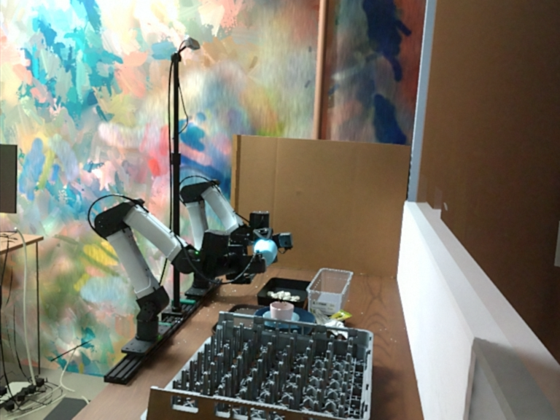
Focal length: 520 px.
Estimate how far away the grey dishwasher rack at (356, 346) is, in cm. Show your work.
Real span ≈ 50.6 cm
Edges: (184, 365), (371, 365)
Span in the image = 371 − 184 = 187 px
Distance = focal length × real span / span in the image = 520 × 50.6 / 187 = 140.7 cm
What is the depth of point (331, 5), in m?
2.342
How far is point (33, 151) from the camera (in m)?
2.756
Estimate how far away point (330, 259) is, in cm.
245.1
